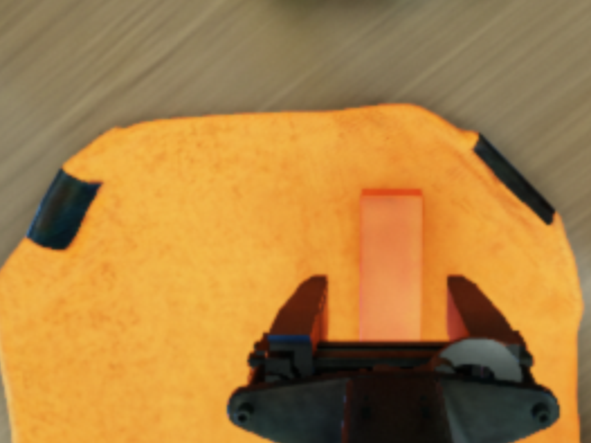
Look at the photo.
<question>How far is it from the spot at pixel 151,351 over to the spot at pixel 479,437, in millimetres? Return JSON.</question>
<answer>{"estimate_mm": 171}</answer>
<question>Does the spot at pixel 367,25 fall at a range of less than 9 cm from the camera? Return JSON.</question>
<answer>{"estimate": false}</answer>
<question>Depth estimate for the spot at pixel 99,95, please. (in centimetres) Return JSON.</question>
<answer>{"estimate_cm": 22.1}</answer>
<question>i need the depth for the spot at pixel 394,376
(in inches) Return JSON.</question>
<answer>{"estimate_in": 5.6}</answer>
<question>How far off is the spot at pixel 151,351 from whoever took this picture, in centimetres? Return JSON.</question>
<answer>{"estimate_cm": 25.9}</answer>
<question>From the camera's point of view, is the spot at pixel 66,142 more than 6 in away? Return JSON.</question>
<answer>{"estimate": true}</answer>
